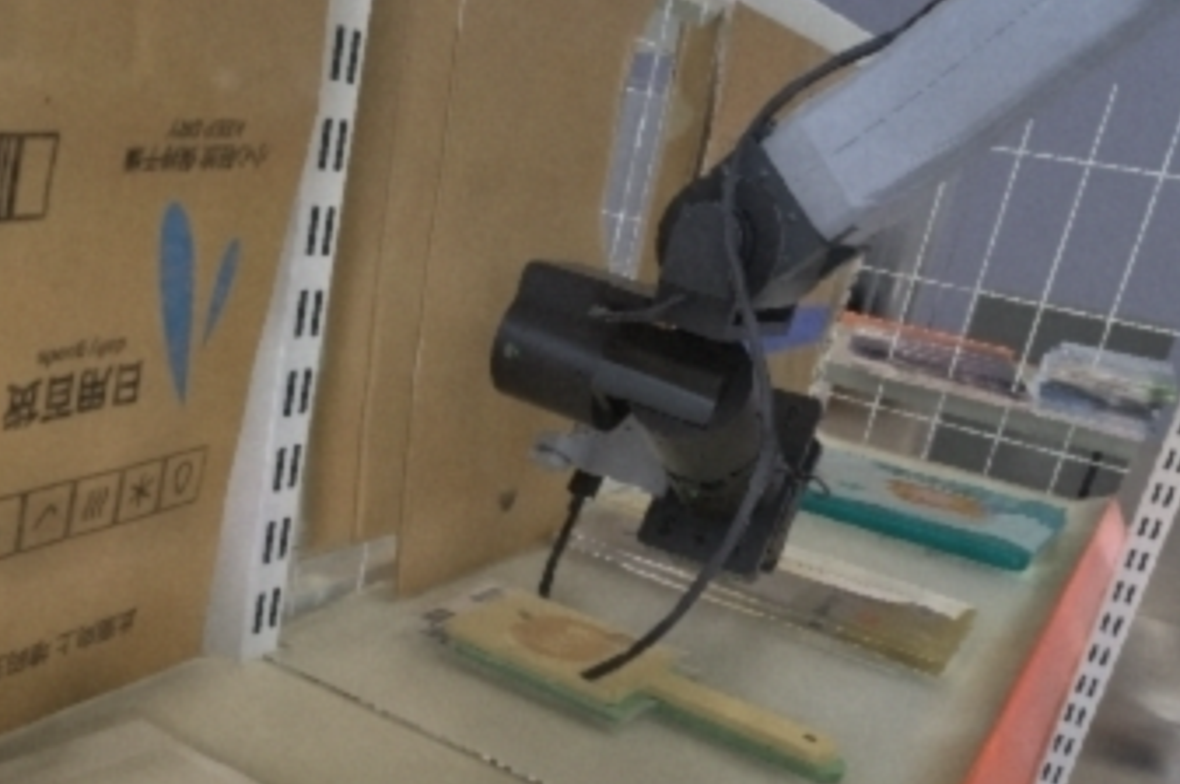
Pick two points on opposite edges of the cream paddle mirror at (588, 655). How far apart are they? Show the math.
True span: about 20.0 cm
Opposite edges: (437, 596), (836, 752)
Span in pixels = sqrt((836 - 437)^2 + (752 - 596)^2) = 428 px
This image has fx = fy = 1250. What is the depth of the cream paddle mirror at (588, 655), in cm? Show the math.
Distance = focal length * true span / span in pixels = 1250 * 20.0 / 428 = 58.4 cm
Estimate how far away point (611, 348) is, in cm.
57.0
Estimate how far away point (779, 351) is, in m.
1.129
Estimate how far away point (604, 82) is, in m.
0.705
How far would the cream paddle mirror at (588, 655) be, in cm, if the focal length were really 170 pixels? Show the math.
Distance = focal length * true span / span in pixels = 170 * 20.0 / 428 = 7.9 cm
